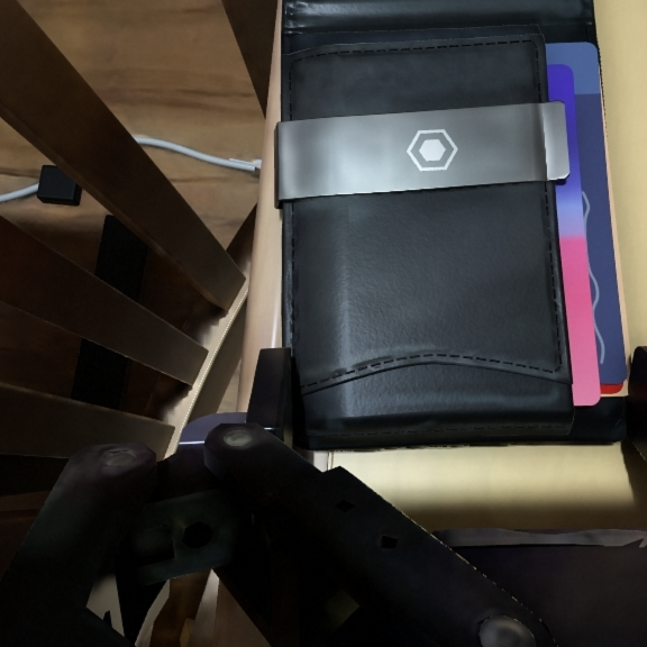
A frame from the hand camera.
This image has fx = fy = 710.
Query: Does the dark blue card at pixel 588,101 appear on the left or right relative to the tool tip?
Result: To grasp the dark blue card at pixel 588,101, the jaws have to slide right.
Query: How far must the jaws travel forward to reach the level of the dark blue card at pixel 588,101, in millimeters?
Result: The forward offset of the dark blue card at pixel 588,101 from the gripper's fingertips along the tool axis is 27 millimeters.
